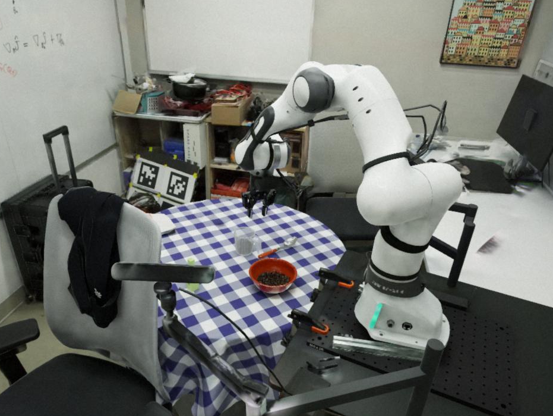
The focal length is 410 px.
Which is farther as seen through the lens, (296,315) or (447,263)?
(447,263)

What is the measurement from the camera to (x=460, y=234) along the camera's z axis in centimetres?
177.8

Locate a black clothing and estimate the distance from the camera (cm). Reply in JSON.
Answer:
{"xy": [83, 262], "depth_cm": 119.2}

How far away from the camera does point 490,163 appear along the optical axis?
250.8 centimetres

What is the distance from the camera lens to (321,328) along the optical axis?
3.343 ft

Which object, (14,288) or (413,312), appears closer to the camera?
(413,312)

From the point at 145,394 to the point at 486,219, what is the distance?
1.597m

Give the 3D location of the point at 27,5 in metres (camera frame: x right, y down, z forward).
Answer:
(-1.283, -1.041, 2.110)

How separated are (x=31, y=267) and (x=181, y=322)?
1421mm

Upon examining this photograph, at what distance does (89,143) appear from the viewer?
108.77 inches

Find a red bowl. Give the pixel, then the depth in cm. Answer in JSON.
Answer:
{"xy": [268, 263], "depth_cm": 146.7}

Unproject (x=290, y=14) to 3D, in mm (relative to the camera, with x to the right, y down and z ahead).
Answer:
(91, -1307, 2820)

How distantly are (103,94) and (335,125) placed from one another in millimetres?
1617

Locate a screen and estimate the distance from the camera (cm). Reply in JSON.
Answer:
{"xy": [539, 113], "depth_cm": 217.6}

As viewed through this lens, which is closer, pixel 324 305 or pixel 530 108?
pixel 324 305

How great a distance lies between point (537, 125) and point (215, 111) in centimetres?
187.7

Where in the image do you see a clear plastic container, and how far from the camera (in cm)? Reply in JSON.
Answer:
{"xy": [241, 244], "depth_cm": 154.2}

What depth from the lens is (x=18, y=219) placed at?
207.7 cm

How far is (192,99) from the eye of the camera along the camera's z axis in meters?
2.980

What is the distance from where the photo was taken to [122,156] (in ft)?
10.239

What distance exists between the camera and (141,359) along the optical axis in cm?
122.6
